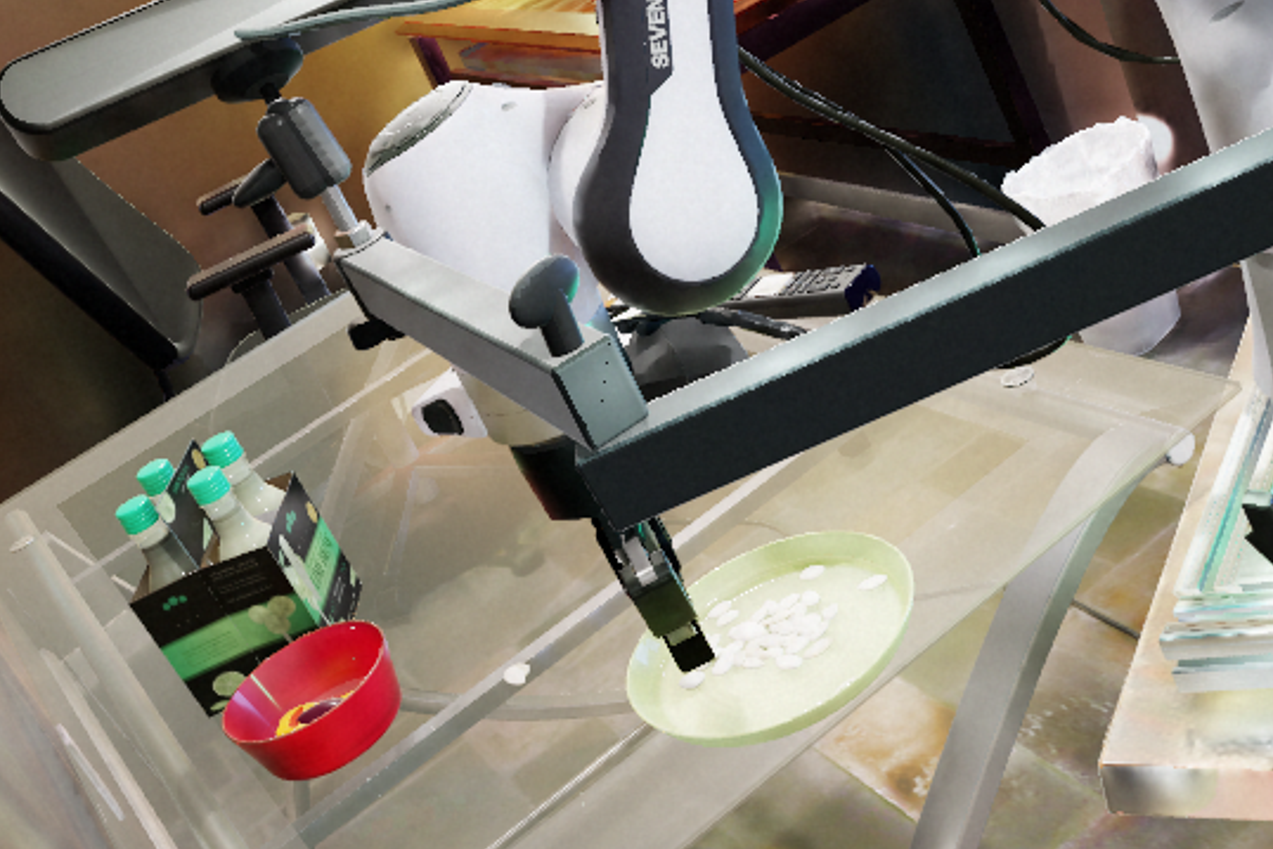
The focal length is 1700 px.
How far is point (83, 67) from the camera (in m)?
0.603
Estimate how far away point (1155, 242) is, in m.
0.446
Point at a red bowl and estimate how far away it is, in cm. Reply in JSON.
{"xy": [244, 720], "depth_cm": 115.1}
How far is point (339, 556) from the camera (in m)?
1.311
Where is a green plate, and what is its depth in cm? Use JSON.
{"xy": [699, 720], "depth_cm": 99.6}
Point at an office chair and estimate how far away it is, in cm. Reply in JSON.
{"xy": [136, 313], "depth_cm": 273.5}
